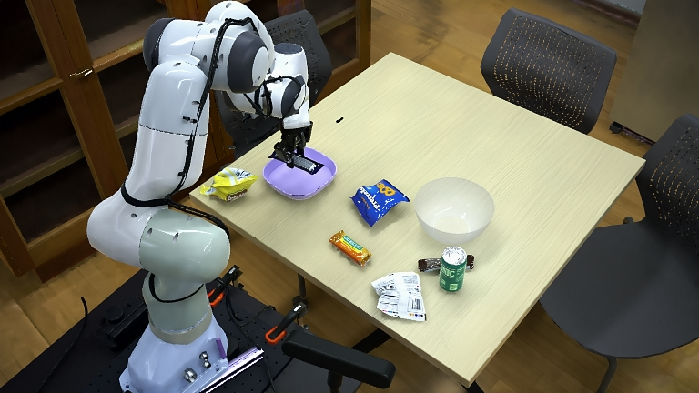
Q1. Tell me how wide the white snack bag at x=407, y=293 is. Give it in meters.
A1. about 0.10 m

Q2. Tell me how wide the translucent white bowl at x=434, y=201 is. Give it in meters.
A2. about 0.19 m

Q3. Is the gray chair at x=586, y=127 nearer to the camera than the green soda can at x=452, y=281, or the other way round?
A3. the green soda can

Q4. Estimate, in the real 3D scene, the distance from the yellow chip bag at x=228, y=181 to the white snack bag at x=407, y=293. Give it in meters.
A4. about 0.57 m

